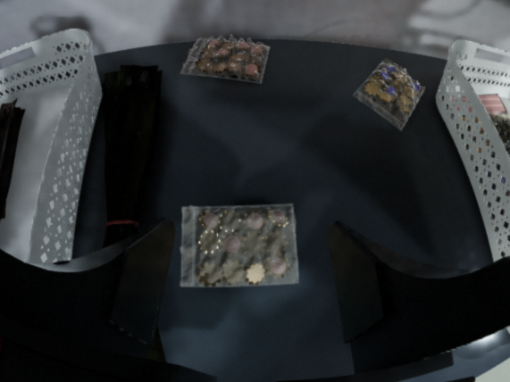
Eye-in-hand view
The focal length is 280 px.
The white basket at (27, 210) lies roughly 211 millimetres from the fingertips.
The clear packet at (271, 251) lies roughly 47 millimetres from the fingertips.
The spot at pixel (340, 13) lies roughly 262 millimetres from the fingertips.
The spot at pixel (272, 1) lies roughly 237 millimetres from the fingertips.
